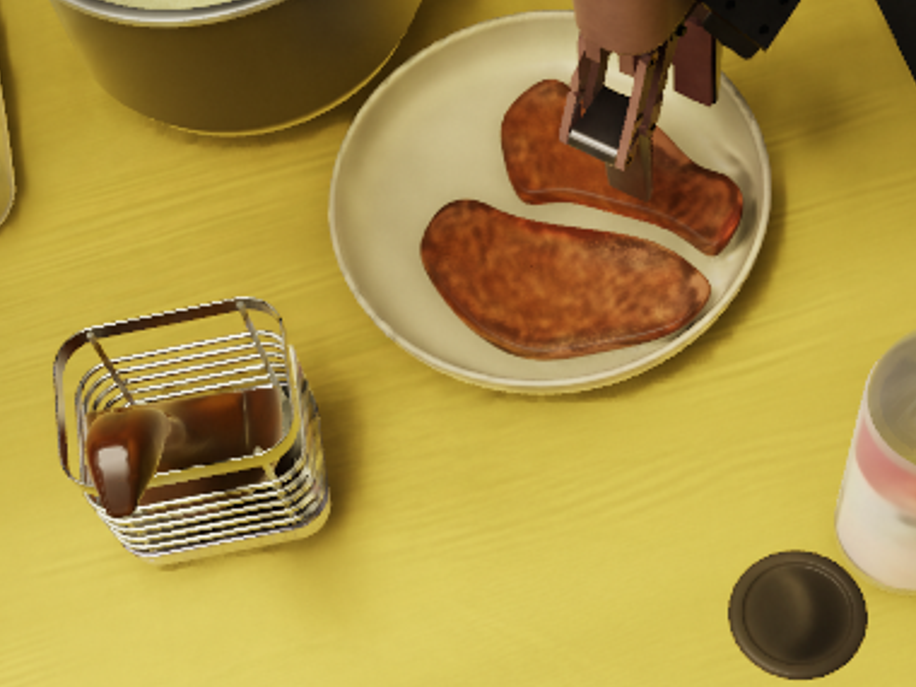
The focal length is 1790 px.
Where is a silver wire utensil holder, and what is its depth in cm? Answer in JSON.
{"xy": [239, 526], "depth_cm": 78.2}
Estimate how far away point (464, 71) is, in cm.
89.0
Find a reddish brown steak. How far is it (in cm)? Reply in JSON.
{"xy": [502, 256], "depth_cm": 83.9}
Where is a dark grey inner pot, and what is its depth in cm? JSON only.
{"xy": [268, 51], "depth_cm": 83.3}
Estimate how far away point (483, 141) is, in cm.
88.1
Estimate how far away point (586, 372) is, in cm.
81.5
